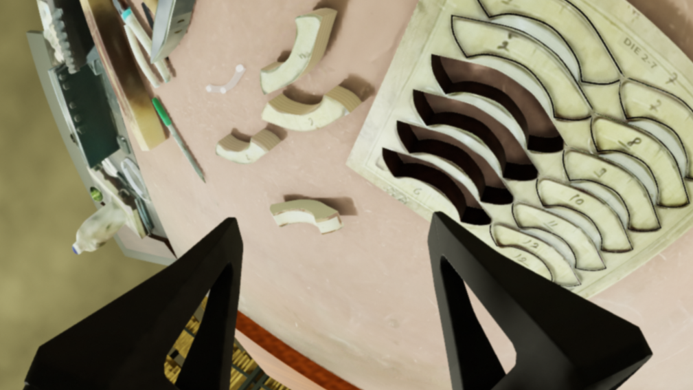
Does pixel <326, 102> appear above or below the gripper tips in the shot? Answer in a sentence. Pixel <326, 102> appears above the gripper tips in the shot.
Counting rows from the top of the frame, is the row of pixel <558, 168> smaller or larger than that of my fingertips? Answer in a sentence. The row number is smaller for pixel <558, 168>.
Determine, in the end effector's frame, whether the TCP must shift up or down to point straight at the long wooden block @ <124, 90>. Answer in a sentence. In the end effector's frame, pointing straight at the long wooden block @ <124, 90> requires the gripper to move down.
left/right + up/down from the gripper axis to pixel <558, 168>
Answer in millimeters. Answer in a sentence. The in-plane displacement from the gripper axis to pixel <558, 168> amounts to 140 mm right and 24 mm down.
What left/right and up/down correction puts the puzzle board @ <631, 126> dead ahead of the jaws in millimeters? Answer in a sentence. For the TCP to aim directly at the puzzle board @ <631, 126>, the required in-plane correction is 168 mm right and 17 mm up.
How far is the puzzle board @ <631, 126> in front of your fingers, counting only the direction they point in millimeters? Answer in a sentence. Along the gripper's pointing direction, the puzzle board @ <631, 126> lies ahead of the fingertips by 43 mm.
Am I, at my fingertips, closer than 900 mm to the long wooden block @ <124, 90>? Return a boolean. True
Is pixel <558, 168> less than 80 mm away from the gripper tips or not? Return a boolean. False
